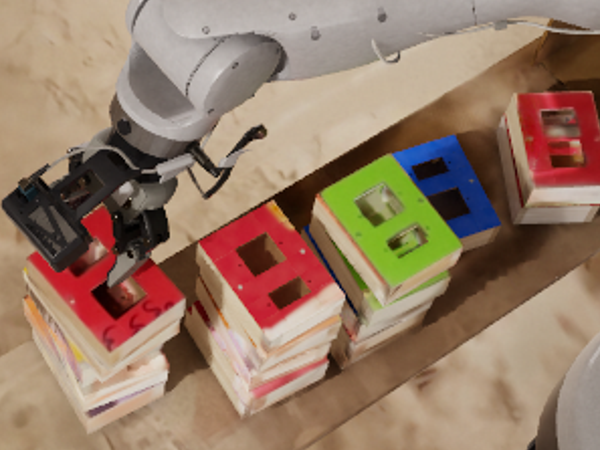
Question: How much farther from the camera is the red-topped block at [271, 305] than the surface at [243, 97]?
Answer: 0.7ft

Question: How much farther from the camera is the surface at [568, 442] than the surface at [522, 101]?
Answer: 1.5ft

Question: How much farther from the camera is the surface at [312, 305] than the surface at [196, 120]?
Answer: 0.7ft

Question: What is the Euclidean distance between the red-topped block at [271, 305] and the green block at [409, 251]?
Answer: 0.5ft

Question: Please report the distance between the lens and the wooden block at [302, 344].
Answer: 4.7ft

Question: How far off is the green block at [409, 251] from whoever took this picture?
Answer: 4.8ft

